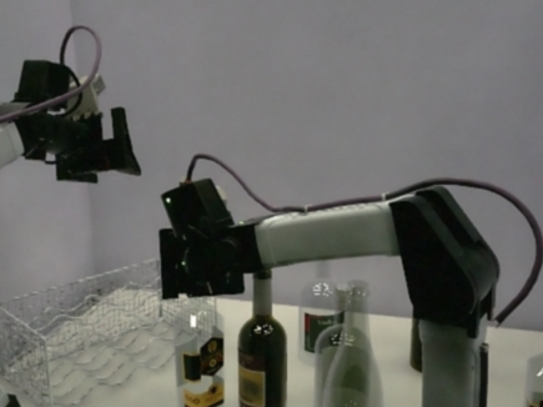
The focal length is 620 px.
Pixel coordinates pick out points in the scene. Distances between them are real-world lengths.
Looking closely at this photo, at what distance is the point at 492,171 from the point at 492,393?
18.53 inches

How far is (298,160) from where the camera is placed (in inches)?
56.25

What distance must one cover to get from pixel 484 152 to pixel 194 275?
812 millimetres

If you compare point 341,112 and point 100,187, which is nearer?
point 341,112

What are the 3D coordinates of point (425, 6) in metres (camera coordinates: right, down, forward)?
(0.318, -0.407, 1.288)

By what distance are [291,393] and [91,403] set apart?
0.355 m

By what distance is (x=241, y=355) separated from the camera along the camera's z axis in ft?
3.011

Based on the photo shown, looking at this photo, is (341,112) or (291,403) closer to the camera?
(291,403)

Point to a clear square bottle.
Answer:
(205, 387)

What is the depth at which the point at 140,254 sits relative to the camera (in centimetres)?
158.9

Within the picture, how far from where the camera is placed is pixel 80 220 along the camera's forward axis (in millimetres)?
1553

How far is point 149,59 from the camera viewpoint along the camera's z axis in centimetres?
145.7

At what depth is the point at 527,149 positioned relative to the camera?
130.5 centimetres

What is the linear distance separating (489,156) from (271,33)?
1.790 feet

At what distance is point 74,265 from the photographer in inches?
60.39

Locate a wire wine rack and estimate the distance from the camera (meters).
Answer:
(26, 336), 1.053 meters

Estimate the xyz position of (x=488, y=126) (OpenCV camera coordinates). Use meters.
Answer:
(0.460, -0.162, 1.313)

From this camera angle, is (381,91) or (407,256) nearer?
(407,256)

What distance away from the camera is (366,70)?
134.6 cm
